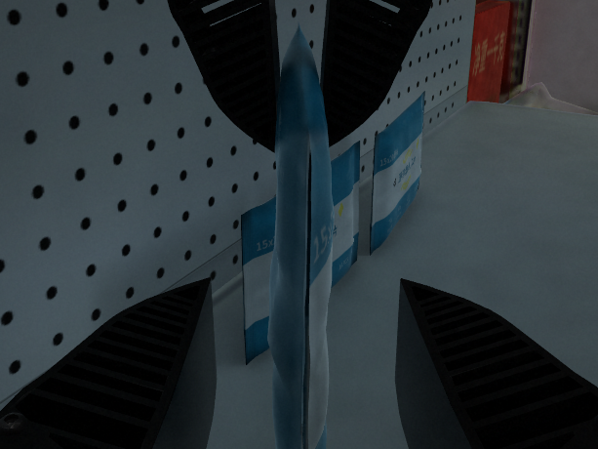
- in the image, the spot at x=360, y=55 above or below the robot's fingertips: Above.
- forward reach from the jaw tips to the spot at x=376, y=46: 1.7 inches.
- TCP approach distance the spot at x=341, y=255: 10.6 inches.
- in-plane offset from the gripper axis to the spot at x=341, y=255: Right by 1.1 inches and down by 4.7 inches.
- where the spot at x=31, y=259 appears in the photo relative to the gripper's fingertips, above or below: Above.
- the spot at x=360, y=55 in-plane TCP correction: Right by 0.5 inches and up by 1.8 inches.
